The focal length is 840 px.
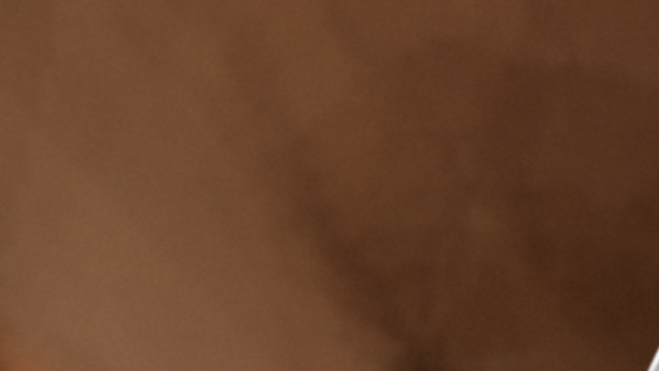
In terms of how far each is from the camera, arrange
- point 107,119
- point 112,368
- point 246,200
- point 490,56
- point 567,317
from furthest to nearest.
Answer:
point 112,368
point 107,119
point 246,200
point 567,317
point 490,56

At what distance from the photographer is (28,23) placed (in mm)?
236

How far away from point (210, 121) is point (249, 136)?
13 mm

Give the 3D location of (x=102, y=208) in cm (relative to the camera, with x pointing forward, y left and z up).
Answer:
(27.9, 7.4, -0.8)

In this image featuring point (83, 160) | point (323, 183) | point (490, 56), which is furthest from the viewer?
point (83, 160)

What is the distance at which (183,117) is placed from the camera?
212mm

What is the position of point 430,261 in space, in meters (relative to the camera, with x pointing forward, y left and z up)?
(0.181, -0.022, -0.016)

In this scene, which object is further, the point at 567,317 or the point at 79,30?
the point at 79,30

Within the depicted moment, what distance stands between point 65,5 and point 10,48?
4.4 centimetres

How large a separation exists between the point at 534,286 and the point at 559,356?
0.063 feet

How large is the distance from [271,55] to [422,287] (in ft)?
0.20

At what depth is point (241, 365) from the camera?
11.14 inches

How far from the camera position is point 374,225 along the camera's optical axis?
0.19 m

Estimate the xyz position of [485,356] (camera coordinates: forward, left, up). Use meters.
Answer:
(0.189, -0.035, -0.039)

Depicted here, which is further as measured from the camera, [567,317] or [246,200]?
[246,200]

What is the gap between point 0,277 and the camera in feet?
1.33

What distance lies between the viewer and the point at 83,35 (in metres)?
0.22

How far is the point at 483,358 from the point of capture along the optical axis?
190 mm

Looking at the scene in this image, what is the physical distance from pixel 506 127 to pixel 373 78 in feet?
0.09

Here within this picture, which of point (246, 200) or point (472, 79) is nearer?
point (472, 79)

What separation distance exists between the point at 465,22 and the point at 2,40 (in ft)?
0.54

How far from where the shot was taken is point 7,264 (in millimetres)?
387

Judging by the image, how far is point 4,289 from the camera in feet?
1.36
